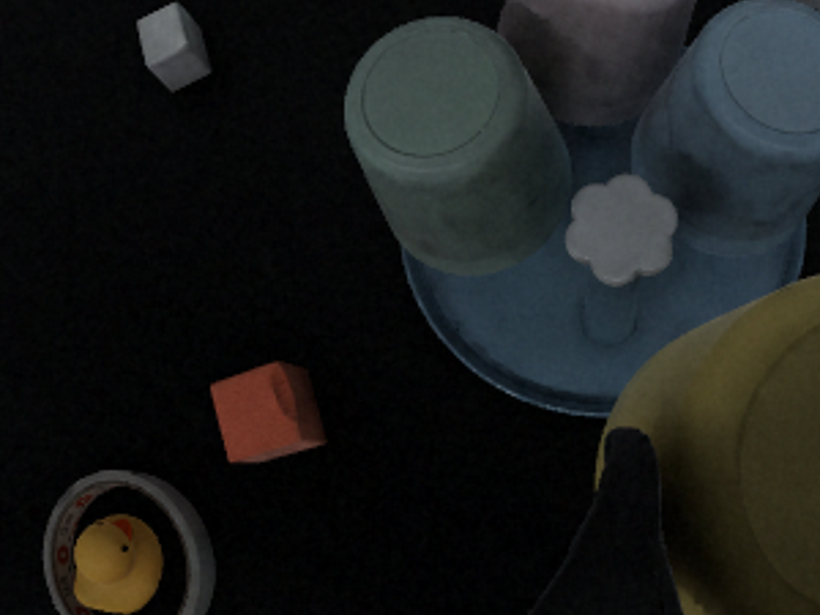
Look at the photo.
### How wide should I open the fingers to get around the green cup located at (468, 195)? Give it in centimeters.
6.1

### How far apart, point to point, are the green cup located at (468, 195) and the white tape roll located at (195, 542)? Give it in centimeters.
20.9

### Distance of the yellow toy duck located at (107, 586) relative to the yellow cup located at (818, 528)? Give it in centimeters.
33.4

